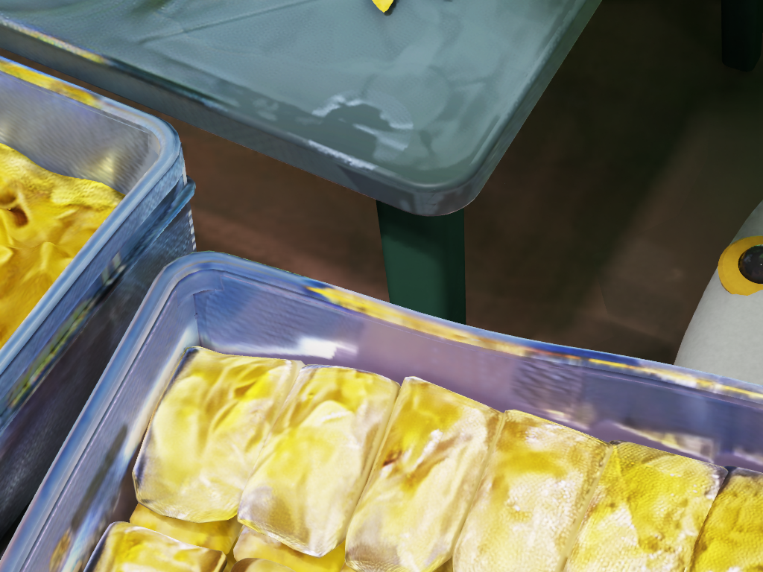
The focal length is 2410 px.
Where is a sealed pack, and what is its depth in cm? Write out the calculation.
Position in the image: (323, 409)
Opposite edges: (267, 436), (369, 474)
Size in pixels = √((369 - 267)² + (474 - 436)²) = 109 px
Physical size ≈ 7.9 cm
Distance from the camera = focal length · physical size / size in pixels = 2410 · 7.9 / 109 = 174.7 cm
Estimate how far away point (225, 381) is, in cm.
173.5
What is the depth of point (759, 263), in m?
2.200
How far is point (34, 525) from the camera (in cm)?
159.2
